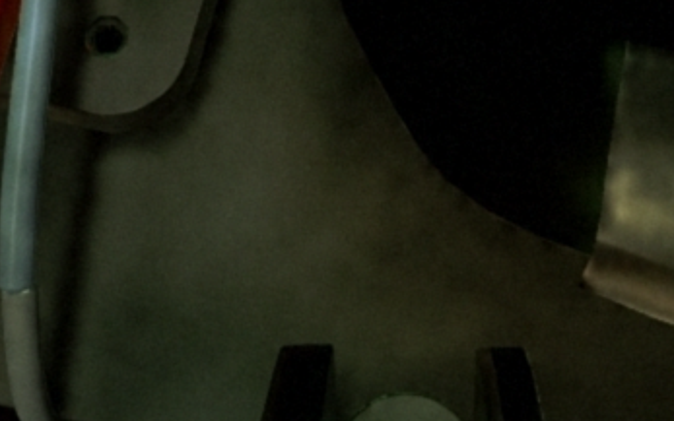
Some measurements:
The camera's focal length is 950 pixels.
> What's the depth of the surface at 641,49 in this frame?
139 mm
> For this image, is the surface at 573,218 less than 60 mm away from the camera?
no
> How far away does the surface at 556,193 sit from the point where this was shot?
140 mm
> Length of the straight line joining the surface at 659,183 and the surface at 410,129?
38 mm
> At what distance from the camera does the surface at 362,359 appear?
147 mm
